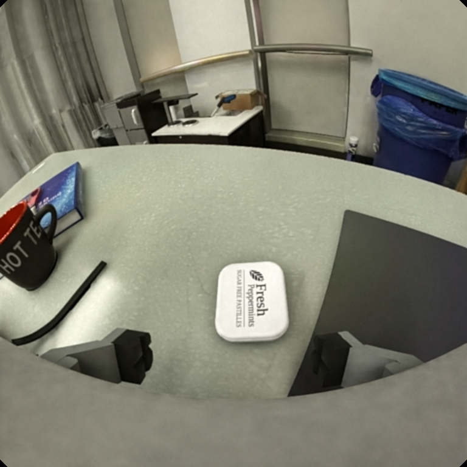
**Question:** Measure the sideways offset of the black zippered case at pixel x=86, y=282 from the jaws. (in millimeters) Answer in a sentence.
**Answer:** For the fingers to line up with the black zippered case at pixel x=86, y=282, the hand should shift 149 millimeters left.

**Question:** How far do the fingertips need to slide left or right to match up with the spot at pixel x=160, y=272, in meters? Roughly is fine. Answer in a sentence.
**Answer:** Laterally, the spot at pixel x=160, y=272 lies away from the gripper tips by 0.07 meters left.

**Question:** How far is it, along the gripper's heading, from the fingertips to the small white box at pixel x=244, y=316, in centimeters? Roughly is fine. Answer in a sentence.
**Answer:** To be level with the small white box at pixel x=244, y=316, the gripper must still advance 6 centimeters.

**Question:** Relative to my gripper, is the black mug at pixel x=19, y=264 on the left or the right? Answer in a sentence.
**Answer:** With the gripper as reference, the black mug at pixel x=19, y=264 sits to the left.

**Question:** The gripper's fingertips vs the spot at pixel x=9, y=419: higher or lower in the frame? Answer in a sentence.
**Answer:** In the frame, the gripper's fingertips appear higher than the spot at pixel x=9, y=419.

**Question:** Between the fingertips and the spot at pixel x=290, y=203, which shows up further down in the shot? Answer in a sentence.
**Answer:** The fingertips are further down in the shot.

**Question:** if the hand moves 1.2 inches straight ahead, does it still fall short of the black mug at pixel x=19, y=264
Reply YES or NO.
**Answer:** YES

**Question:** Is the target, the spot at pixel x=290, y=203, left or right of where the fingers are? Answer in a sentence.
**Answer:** Compared with the jaws, the spot at pixel x=290, y=203 is off to the right.

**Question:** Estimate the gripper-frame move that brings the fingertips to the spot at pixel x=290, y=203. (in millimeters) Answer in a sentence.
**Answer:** The fingertips will meet the spot at pixel x=290, y=203 after a gripper-frame move of 62 millimeters right, 82 millimeters up and 151 millimeters forward.

